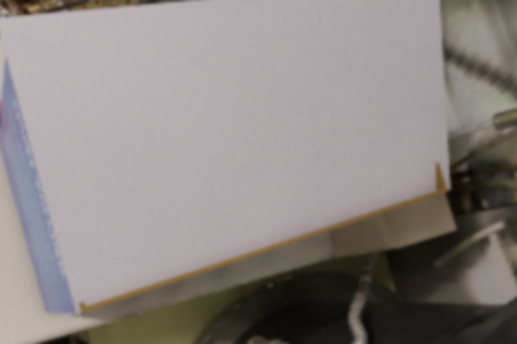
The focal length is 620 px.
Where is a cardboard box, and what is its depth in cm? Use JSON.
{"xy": [152, 159], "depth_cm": 36.3}
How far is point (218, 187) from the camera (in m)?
0.390
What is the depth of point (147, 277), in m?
0.376
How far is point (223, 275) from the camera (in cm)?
63.0
